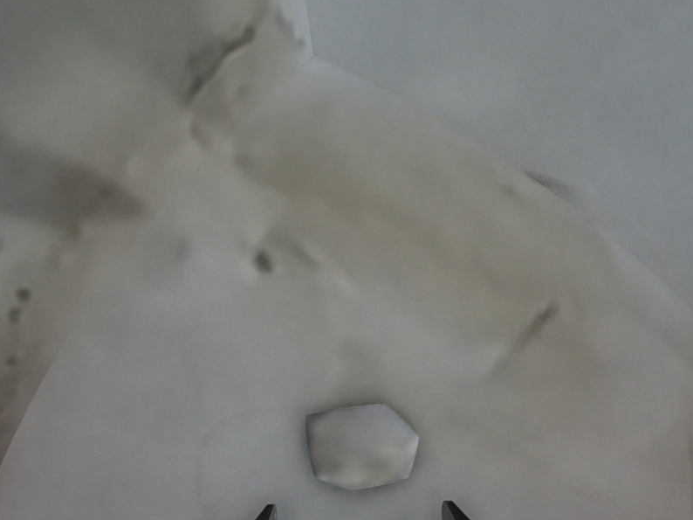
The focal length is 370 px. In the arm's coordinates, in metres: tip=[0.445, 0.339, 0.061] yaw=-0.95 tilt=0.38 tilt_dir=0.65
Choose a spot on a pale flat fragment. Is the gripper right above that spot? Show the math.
Pale flat fragment: at (340, 450)
Where the gripper would land: (358, 487)
Gap right in the image ≈ -0.006 m
Gap up in the image ≈ 0.015 m
Image right, in the arm's axes = (cos(yaw), sin(yaw)) = (cos(-0.95), sin(-0.95)) = (0.582, -0.813)
Image up, in the arm's axes = (-sin(yaw), cos(yaw)) = (0.813, 0.582)
Move = gap right * image right + gap up * image up = -0.006 * (0.582, -0.813) + 0.015 * (0.813, 0.582) = (0.009, 0.014) m
Target = tip + move = (0.445, 0.339) + (0.009, 0.014) = (0.454, 0.353) m
Distance to move = sqrt(0.009^2 + 0.014^2) = 0.017 m
Lined up (within 0.02 m)? 0.017 < 0.02, so yes
